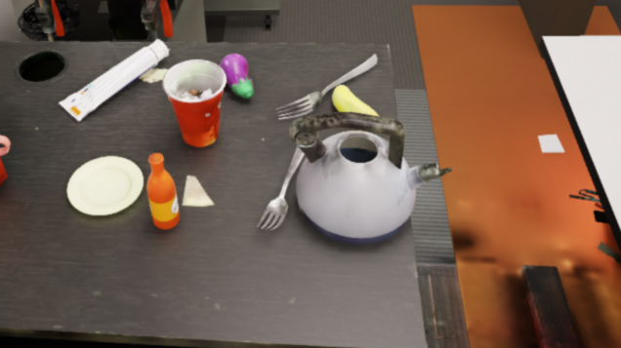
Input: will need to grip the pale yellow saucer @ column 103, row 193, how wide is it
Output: approx. 3.8in
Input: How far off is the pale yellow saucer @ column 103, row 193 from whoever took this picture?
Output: approx. 36.1in
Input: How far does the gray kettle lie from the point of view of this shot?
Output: approx. 31.6in
